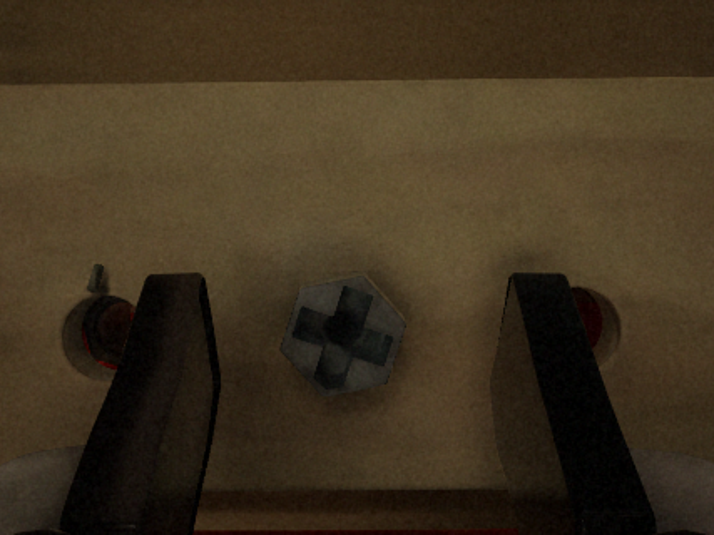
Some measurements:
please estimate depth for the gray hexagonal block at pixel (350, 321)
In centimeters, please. roughly 12.0 cm
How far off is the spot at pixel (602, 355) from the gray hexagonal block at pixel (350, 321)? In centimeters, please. roughly 4.5 cm
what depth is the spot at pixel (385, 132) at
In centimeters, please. roughly 12.1 cm
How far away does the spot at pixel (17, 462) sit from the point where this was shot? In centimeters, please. roughly 7.1 cm
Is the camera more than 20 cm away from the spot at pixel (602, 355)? no
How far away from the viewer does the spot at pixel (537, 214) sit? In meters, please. roughly 0.122 m
